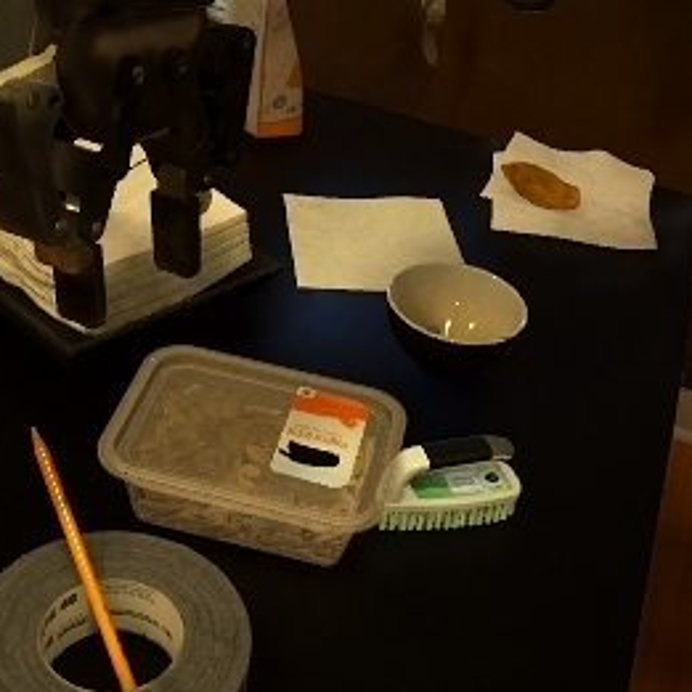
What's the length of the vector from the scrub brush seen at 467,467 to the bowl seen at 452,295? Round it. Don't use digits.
Eight inches
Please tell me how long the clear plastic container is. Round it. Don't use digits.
Seven inches
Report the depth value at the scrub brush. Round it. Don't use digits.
Twenty-nine inches
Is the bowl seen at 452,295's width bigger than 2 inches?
Yes
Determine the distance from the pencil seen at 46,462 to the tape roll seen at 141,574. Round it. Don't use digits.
Three inches
